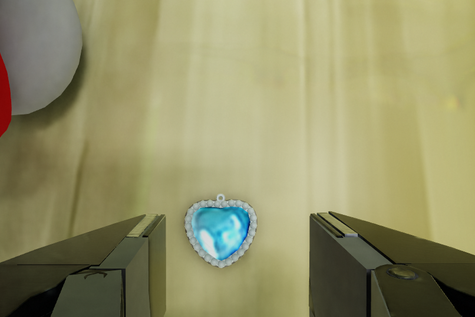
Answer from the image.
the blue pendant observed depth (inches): 6.0
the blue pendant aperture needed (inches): 1.3
